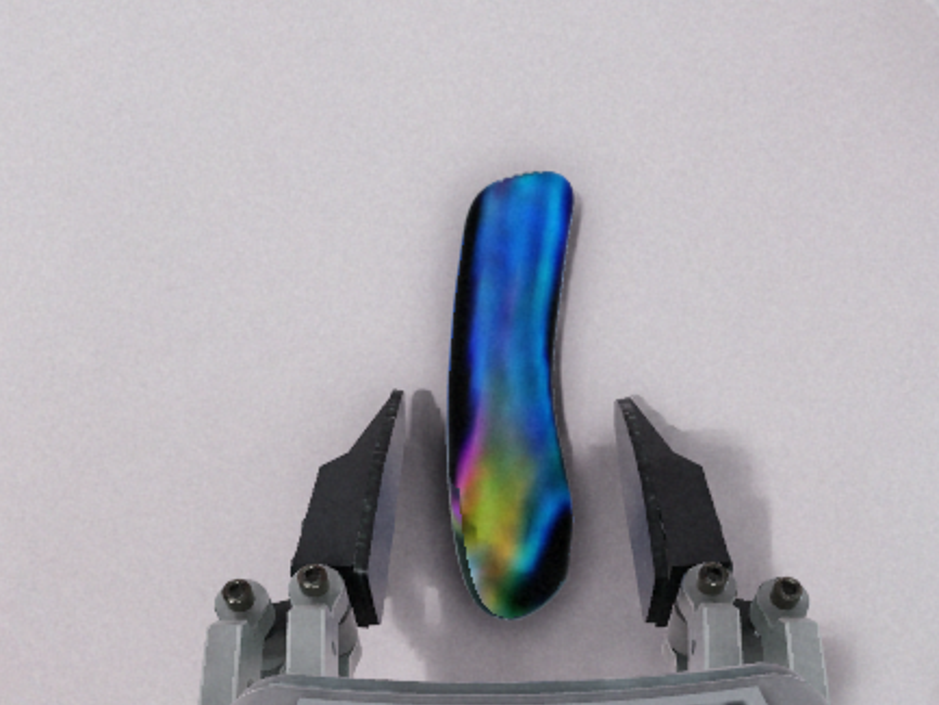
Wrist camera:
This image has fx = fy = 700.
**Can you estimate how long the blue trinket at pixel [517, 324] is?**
About 11.3 cm.

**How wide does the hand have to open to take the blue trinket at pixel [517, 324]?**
Close to 2.6 cm.

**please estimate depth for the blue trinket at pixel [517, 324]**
The blue trinket at pixel [517, 324] sits about 17.0 cm away.

